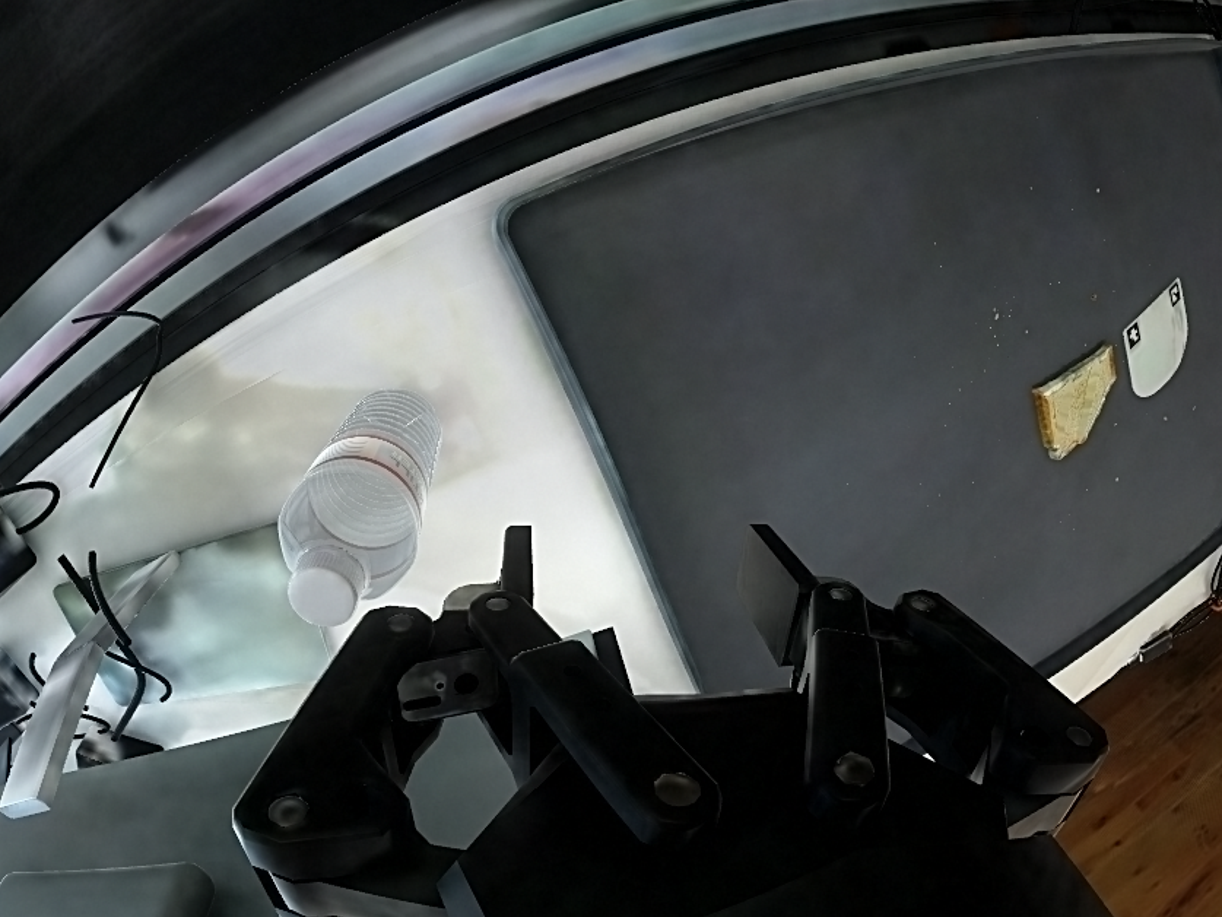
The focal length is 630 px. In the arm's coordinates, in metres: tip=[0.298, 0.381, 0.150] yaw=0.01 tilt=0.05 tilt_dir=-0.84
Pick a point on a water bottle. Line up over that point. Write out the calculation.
Water bottle: at (356, 491)
Spot straight below the gripper: (560, 372)
Gap right in the image ≈ -0.092 m
Gap up in the image ≈ -0.012 m
Image right, in the arm's axes = (cos(yaw), sin(yaw)) = (cos(0.01), sin(0.01)) = (1.000, 0.010)
Image up, in the arm's axes = (-sin(yaw), cos(yaw)) = (-0.010, 1.000)
Move = gap right × image right + gap up × image up = -0.092 × (1.000, 0.010) + (-0.012) × (-0.010, 1.000) = (-0.092, -0.013) m
Target = tip + move = (0.298, 0.381) + (-0.092, -0.013) = (0.206, 0.368) m
Length of the move = √((-0.092)² + (-0.013)²) = 0.093 m
Lined up already (within 0.02 m)? 0.093 ≥ 0.02, so no
